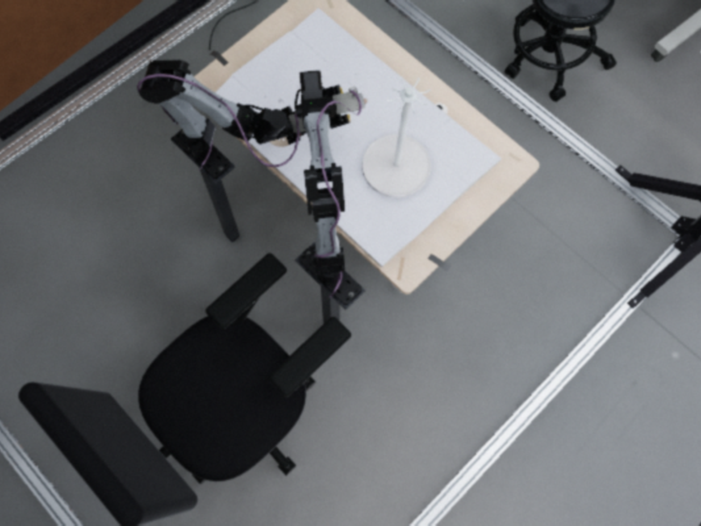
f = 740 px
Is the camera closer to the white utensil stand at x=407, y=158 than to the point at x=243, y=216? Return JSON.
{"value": true}

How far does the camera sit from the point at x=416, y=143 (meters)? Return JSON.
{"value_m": 2.31}

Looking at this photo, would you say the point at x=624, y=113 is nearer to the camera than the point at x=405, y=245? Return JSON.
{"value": false}

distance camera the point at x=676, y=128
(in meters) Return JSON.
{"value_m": 3.08}

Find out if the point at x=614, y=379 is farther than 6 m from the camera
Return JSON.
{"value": false}

